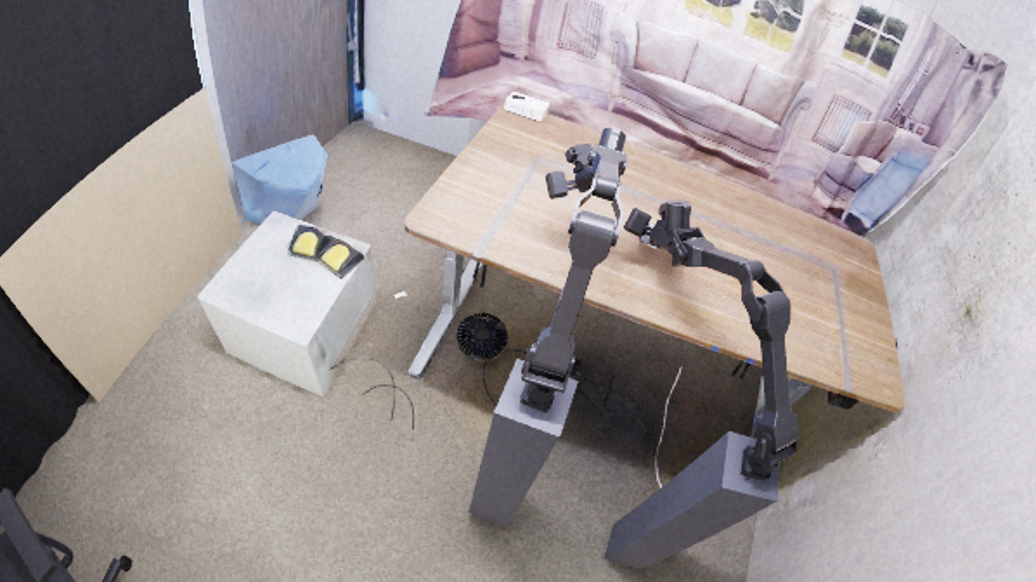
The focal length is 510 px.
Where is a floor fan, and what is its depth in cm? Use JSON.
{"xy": [484, 335], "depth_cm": 201.9}
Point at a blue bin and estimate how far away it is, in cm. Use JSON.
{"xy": [298, 174], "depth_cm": 193.5}
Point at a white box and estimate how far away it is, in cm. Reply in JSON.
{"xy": [316, 310], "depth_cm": 160.8}
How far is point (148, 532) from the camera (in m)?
1.19
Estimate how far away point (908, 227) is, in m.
1.49
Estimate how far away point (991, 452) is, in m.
0.76
